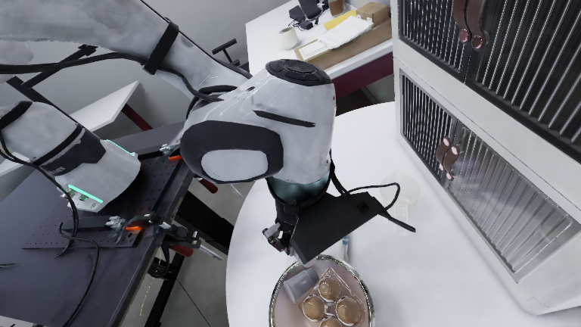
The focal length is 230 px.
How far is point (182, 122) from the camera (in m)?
0.81
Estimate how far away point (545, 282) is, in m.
0.31
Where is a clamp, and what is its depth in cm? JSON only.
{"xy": [190, 241], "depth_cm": 55.0}
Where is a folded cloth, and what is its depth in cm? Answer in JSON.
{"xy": [351, 27], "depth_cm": 106.1}
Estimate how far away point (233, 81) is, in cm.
29.0
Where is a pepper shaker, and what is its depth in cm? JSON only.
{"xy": [292, 287], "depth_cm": 44.9}
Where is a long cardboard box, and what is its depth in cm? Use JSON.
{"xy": [358, 45], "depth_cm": 105.4}
